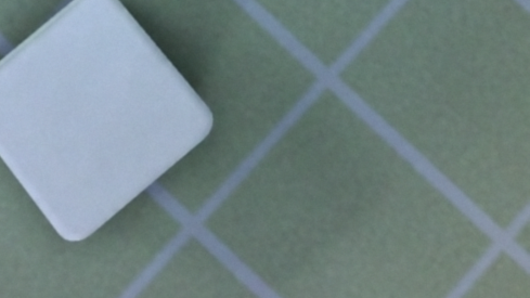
Input: Let's figure out how wide the white block is. Report lengths in mm.
Output: approx. 33 millimetres
Input: Need depth of the white block from the camera. Report lengths in mm.
Output: approx. 225 millimetres
